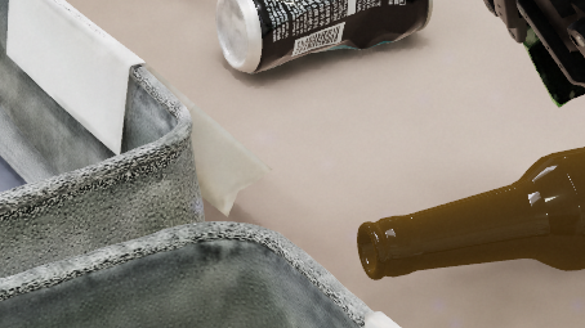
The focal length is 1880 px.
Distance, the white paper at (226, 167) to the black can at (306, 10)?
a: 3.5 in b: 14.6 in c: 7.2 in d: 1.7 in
c
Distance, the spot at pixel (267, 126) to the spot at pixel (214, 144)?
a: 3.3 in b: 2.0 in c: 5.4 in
c
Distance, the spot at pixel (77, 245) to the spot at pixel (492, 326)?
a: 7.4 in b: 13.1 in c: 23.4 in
a
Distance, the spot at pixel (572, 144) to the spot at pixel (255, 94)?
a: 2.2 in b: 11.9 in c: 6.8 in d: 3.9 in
c
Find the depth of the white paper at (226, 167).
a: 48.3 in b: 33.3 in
b
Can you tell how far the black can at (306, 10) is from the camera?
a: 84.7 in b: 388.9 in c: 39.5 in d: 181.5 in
c
